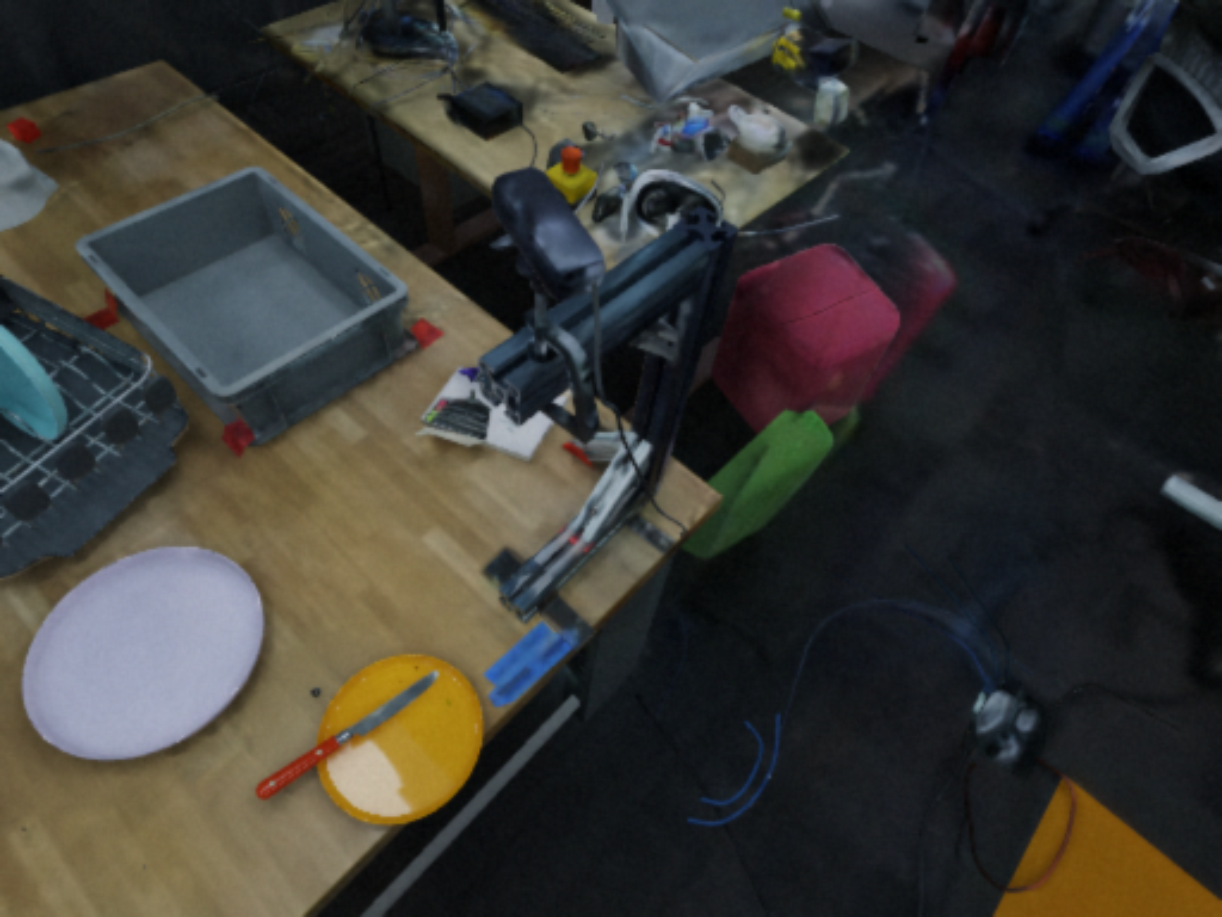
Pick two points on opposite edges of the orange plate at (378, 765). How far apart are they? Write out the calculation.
True size ≈ 17.7 cm
Edge pixels: (346, 685), (455, 795)
Size in the image = √((455 − 346)² + (795 − 685)²) = 155 px
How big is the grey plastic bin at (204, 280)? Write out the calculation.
True size ≈ 40.9 cm
Edge pixels: (170, 200), (348, 390)
Size in the image = √((348 − 170)² + (390 − 200)²) = 260 px
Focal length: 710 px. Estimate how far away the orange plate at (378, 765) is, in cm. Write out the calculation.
Distance from the camera = focal length × true size / size in the image = 710 × 17.7 / 155 = 81.1 cm
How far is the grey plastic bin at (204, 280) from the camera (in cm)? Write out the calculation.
Distance from the camera = focal length × true size / size in the image = 710 × 40.9 / 260 = 111.7 cm
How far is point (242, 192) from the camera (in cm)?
114.0
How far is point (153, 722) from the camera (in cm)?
77.0
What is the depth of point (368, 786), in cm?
74.9
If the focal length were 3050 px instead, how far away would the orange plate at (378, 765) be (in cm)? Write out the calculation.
Distance from the camera = focal length × true size / size in the image = 3050 × 17.7 / 155 = 348.3 cm
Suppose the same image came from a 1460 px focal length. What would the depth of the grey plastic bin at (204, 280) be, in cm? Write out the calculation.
Distance from the camera = focal length × true size / size in the image = 1460 × 40.9 / 260 = 229.7 cm
